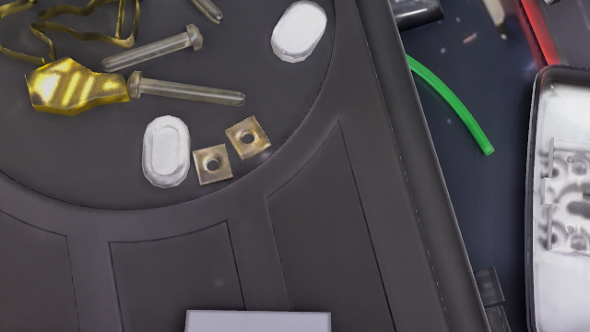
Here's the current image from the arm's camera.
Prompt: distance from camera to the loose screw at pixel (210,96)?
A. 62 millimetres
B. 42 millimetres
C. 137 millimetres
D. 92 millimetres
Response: C

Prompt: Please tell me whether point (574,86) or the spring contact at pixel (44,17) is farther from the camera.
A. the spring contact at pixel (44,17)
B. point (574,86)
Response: B

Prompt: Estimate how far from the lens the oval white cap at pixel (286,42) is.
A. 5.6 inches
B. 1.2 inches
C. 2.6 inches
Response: A

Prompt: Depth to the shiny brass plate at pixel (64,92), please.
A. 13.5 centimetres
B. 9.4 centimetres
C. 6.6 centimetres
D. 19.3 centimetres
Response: A

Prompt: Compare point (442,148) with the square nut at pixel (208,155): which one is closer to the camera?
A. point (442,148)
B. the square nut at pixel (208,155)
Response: B

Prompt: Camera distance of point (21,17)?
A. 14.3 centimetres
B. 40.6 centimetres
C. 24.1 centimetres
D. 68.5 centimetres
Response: A

